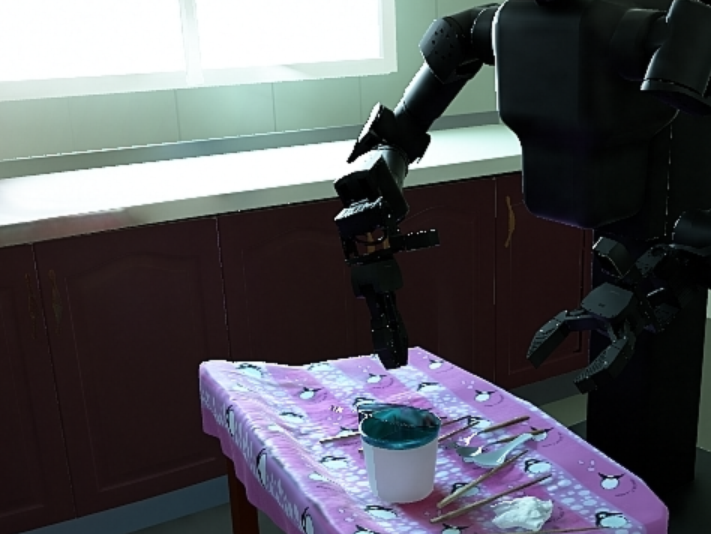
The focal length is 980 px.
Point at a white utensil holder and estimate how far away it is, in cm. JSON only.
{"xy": [381, 428], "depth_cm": 142.2}
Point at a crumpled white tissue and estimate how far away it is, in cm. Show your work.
Pixel: (522, 512)
Edges: (495, 511), (550, 514)
Apparent span = √((550 - 495)² + (514 - 511)²) = 55 px
Real span ≈ 8.4 cm
Distance from the camera = focal length × real span / apparent span = 980 × 8.4 / 55 = 149.7 cm
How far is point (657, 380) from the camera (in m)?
1.830
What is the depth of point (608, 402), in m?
1.898
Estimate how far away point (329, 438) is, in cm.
168.6
